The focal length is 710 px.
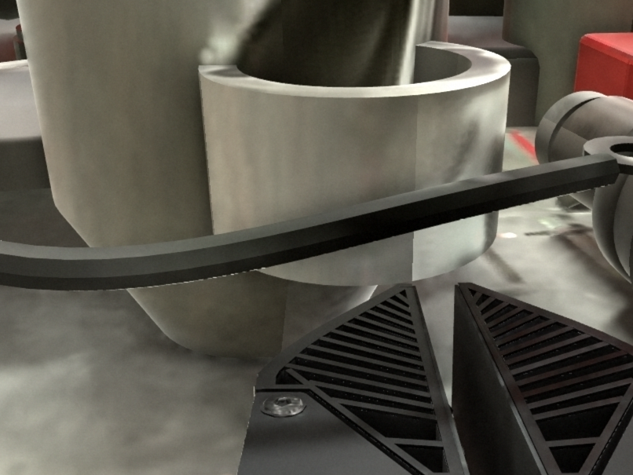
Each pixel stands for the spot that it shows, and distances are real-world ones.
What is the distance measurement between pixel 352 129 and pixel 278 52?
0.090 feet

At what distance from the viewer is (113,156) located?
0.127 metres

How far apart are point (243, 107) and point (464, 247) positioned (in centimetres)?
3.9

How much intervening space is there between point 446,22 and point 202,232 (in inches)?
2.54

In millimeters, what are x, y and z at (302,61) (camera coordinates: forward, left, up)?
(117, 2, 29)

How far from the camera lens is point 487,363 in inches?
4.06

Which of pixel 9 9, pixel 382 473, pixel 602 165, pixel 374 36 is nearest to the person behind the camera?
pixel 382 473

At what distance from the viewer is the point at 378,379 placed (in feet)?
0.321

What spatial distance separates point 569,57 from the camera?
0.998 feet

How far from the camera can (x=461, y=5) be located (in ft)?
1.384

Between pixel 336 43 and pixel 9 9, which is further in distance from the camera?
pixel 9 9

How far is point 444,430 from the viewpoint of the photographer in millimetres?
83

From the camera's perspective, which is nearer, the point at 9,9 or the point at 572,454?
the point at 572,454

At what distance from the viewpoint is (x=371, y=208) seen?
3.34 inches

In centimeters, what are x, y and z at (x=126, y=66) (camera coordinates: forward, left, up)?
(11.8, 3.1, 2.8)

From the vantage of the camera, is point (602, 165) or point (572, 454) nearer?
point (572, 454)

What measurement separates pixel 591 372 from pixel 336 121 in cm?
5.0

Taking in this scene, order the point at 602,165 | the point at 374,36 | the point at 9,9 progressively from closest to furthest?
the point at 602,165, the point at 374,36, the point at 9,9

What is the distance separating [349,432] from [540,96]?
268mm

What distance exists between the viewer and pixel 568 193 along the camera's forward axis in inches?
3.85

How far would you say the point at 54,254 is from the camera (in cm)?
8.0

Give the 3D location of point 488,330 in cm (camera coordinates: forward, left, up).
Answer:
(11.1, -2.7, -1.5)

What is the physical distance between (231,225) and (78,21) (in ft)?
0.141
